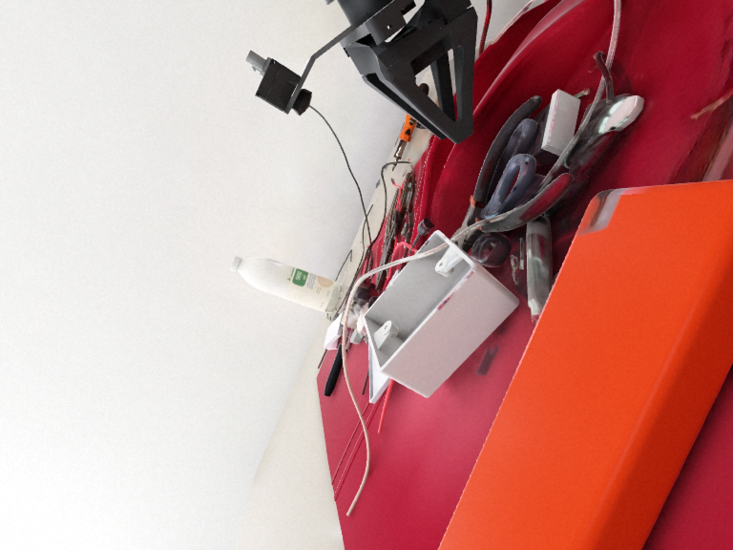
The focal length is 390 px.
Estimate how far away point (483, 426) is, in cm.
25.4
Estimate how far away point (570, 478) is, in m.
0.147
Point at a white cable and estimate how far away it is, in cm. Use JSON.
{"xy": [357, 407], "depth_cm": 38.0}
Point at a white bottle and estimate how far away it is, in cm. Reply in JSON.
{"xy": [319, 292], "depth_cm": 100.0}
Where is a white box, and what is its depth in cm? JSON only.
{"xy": [452, 323], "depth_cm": 25.7}
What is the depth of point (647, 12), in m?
0.242
